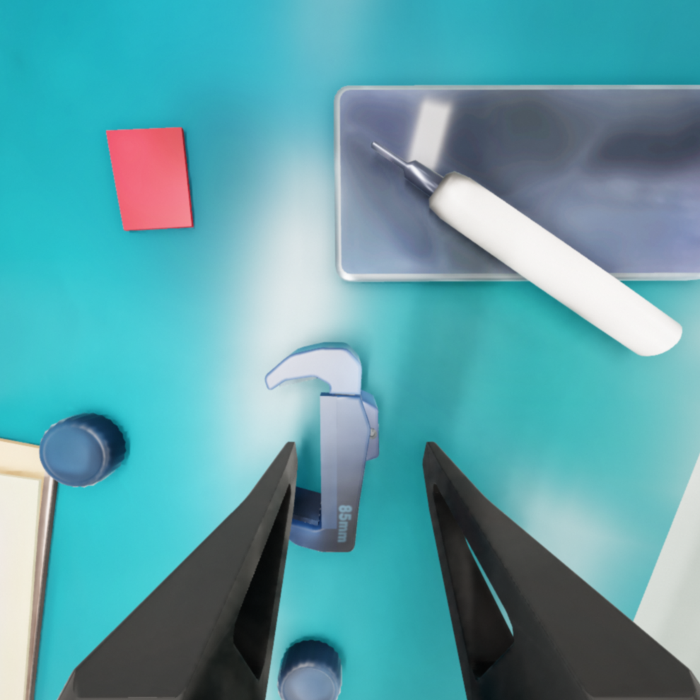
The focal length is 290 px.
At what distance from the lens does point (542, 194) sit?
0.116 m

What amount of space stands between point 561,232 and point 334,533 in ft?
0.508

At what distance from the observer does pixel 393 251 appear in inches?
4.66

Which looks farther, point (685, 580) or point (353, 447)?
point (685, 580)

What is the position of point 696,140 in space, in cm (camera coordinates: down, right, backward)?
(-8.3, 13.7, -11.5)

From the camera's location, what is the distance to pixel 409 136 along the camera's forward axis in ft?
0.369

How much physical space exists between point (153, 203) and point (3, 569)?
187 millimetres

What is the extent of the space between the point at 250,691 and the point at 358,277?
12.6 centimetres

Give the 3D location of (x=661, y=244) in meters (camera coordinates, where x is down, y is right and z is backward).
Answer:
(-0.044, 0.128, -0.120)

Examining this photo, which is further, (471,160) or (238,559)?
(471,160)

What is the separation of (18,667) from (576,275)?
316 mm

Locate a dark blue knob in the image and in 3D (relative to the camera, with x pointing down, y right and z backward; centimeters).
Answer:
(88,461), at (4.9, -11.5, -12.7)

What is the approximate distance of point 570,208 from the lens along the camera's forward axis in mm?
117

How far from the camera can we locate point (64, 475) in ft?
0.420

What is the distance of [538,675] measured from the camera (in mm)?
54

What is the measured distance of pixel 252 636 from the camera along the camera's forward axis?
0.277ft

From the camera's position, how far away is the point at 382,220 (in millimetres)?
117

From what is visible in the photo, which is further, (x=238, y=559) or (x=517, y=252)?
(x=517, y=252)
